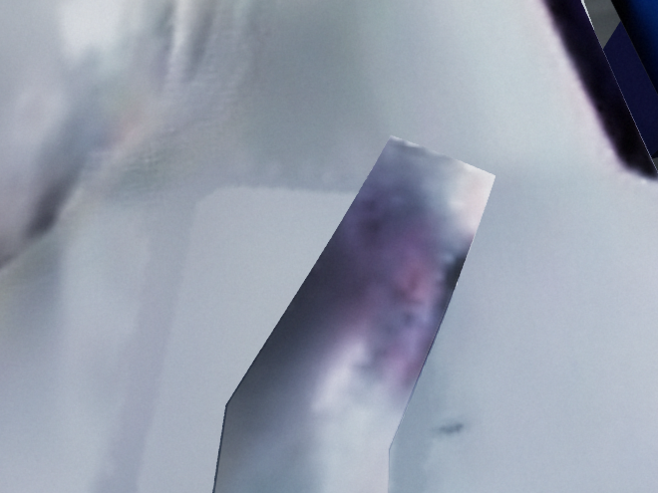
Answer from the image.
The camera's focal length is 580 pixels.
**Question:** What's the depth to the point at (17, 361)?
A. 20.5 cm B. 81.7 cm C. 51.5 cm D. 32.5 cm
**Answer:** A

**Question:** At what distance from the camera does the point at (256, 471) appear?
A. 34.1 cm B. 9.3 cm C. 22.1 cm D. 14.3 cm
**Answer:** B

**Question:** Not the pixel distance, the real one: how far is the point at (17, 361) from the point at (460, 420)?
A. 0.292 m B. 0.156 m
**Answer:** B

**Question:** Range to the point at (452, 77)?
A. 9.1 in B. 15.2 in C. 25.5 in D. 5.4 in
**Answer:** A

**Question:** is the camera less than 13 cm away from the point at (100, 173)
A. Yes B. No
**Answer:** B

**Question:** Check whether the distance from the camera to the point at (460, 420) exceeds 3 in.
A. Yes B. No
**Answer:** A

